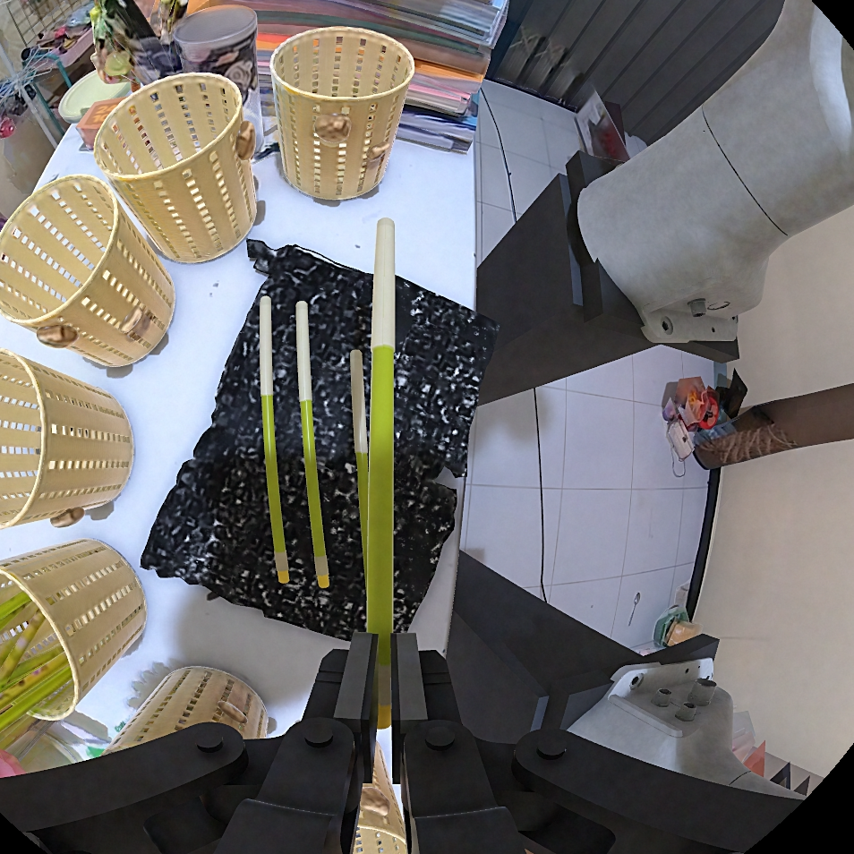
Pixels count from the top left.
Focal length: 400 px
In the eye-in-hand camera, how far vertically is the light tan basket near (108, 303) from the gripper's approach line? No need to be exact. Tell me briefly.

Just 12 centimeters up.

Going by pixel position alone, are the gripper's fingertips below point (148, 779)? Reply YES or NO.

NO.

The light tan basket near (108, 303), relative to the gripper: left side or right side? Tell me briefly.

The answer is left.

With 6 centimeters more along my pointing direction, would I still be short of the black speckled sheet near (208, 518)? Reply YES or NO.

YES

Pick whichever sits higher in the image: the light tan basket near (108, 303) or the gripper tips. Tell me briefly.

The light tan basket near (108, 303) is higher in the image.

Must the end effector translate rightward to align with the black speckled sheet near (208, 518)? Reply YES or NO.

NO

